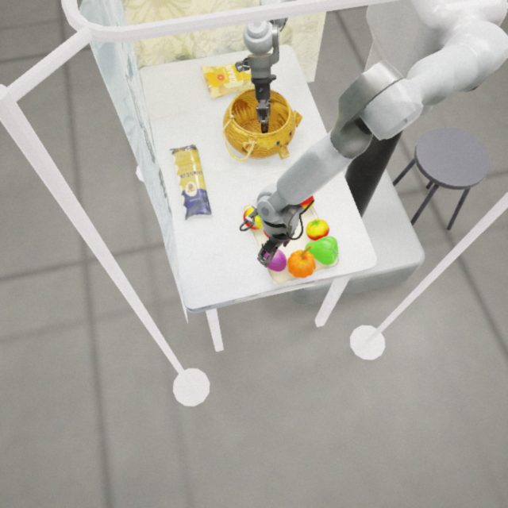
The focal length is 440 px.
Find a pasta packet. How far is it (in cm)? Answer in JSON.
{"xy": [194, 185], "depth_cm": 144.4}
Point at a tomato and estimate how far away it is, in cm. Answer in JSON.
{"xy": [321, 229], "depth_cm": 133.3}
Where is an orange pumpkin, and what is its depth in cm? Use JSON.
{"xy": [300, 259], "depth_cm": 130.3}
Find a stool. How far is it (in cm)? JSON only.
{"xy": [468, 165], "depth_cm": 187.3}
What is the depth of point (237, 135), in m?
1.418
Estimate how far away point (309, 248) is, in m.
1.276
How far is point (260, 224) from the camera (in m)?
1.356
